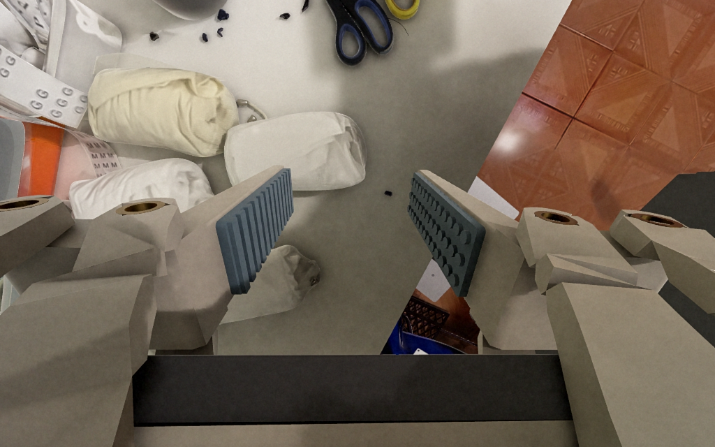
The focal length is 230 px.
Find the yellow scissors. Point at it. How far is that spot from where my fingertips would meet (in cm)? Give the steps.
Where the fingertips would meet: pixel (351, 189), depth ~ 10.4 cm
Yellow scissors: pixel (399, 10), depth ~ 29.8 cm
Forward = object depth - fingertip depth = 29.8 - 10.4 = 19.4 cm
Right of the fingertips ~ 5.6 cm
Down from the fingertips ~ -25.5 cm
Distance = sqrt(forward**2 + right**2 + down**2) = sqrt(19.4**2 + 5.6**2 + (-25.5)**2) = 32.5 cm
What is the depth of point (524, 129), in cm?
112.7
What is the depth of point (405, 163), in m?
0.343
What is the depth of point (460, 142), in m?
0.335
